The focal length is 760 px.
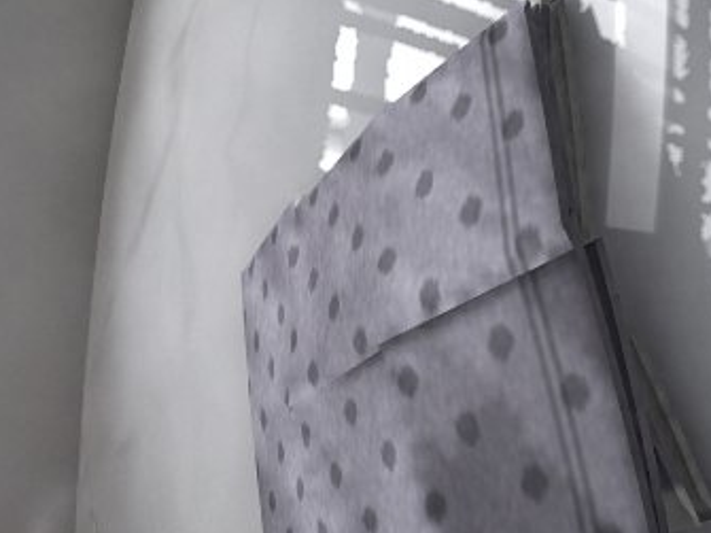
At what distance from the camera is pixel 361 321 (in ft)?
0.779

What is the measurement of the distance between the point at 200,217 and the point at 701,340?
358mm

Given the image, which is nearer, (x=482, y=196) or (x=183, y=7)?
(x=482, y=196)

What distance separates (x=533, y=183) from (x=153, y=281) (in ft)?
1.354

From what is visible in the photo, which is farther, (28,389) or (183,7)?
(28,389)

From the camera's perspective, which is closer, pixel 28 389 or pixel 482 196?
pixel 482 196

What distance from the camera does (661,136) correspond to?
19.2 cm

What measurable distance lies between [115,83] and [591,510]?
69.0 centimetres

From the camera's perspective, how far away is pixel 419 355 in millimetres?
212

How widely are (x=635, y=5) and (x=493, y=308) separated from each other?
0.099 meters

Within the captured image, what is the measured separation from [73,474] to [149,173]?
0.345 metres

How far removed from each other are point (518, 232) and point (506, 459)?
0.057 m

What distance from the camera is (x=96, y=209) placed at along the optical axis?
73.5cm

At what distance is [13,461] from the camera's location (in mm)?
698

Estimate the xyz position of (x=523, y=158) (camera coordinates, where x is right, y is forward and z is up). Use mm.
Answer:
(43, 192, 28)

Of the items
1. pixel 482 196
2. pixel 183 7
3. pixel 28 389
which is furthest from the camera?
pixel 28 389

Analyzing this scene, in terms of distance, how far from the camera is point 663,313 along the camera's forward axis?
0.185 m

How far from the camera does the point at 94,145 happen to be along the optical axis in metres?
0.731

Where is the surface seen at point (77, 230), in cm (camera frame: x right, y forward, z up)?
(-27.6, 72.6, 4.0)

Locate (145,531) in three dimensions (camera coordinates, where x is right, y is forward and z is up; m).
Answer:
(-0.154, 0.519, -0.192)

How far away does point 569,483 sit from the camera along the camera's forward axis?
0.557ft

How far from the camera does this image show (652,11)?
19.7 centimetres

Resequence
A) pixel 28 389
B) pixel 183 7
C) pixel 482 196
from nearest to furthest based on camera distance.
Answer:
pixel 482 196 → pixel 183 7 → pixel 28 389
